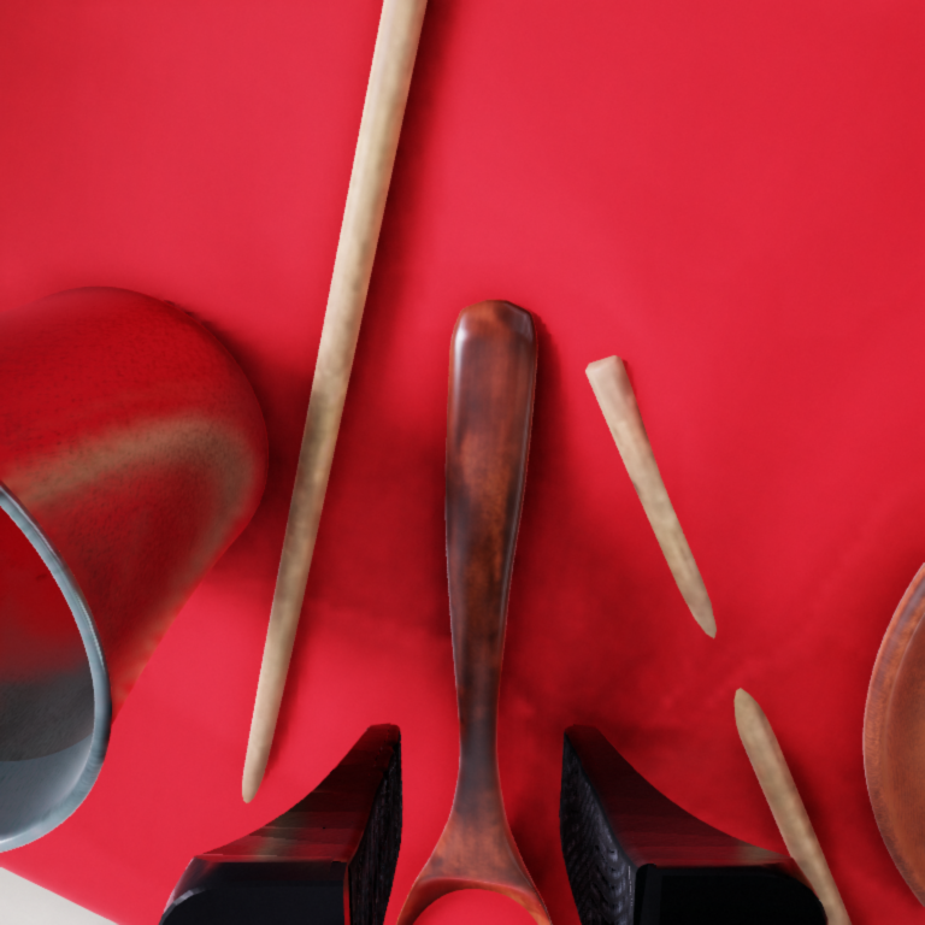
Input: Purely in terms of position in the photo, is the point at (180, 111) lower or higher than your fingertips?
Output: Higher
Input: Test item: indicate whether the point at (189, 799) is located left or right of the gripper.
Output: left
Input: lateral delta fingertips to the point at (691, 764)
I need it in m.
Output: right: 0.044
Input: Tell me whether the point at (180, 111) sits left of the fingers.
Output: Yes
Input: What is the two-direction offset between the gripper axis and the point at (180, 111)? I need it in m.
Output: left: 0.054, then up: 0.129
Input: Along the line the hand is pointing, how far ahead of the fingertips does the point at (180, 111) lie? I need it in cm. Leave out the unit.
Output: 0.6
